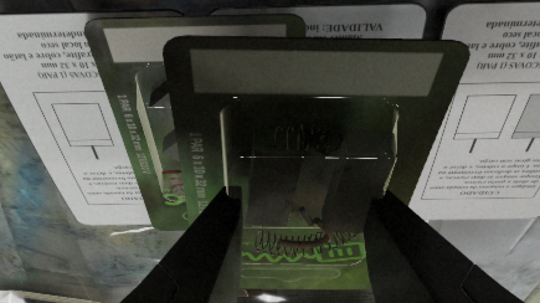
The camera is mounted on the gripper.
I need to know if the green blister card at column 304, row 211 is closer than 30 centimeters to the camera.
[1] No
[2] Yes
Answer: 2
Depth of point column 497, row 5 from the viewer?
[1] 32.8 centimeters
[2] 15.9 centimeters
[3] 67.6 centimeters
Answer: 2
Please tell me the depth of point column 50, row 13 as seen from the camera.
[1] 54.2 centimeters
[2] 36.1 centimeters
[3] 24.1 centimeters
[4] 16.0 centimeters
Answer: 4
From where this photo was taken, how far away is point column 287, row 0?
[1] 37.3 centimeters
[2] 17.2 centimeters
Answer: 2
What's the range from the camera to point column 94, row 224?
[1] 52.9 centimeters
[2] 24.5 centimeters
Answer: 2
How far back is point column 94, row 103 relative to point column 401, row 232, as seen by the camera?
[1] 13.5 centimeters
[2] 3.2 centimeters
[3] 6.6 centimeters
Answer: 3
Judging from the image, how far is the green blister card at column 304, row 211 from point column 518, row 173?
[1] 6.7 centimeters
[2] 10.3 centimeters
[3] 15.9 centimeters
[4] 4.4 centimeters
Answer: 2
Where along the depth axis is point column 518, row 173, counting from the camera?
[1] 9.9 centimeters
[2] 21.6 centimeters
Answer: 2
